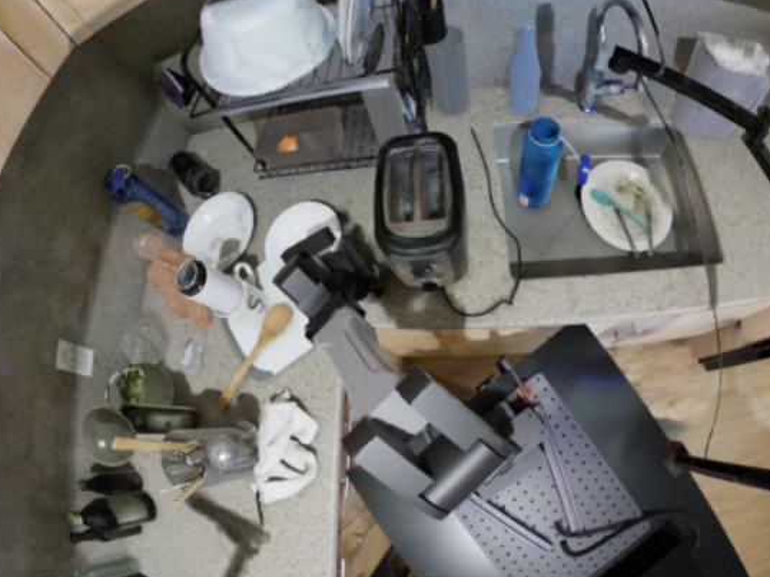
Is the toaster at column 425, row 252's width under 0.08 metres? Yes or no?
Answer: No.
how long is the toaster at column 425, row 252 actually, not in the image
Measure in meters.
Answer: 0.290 metres.
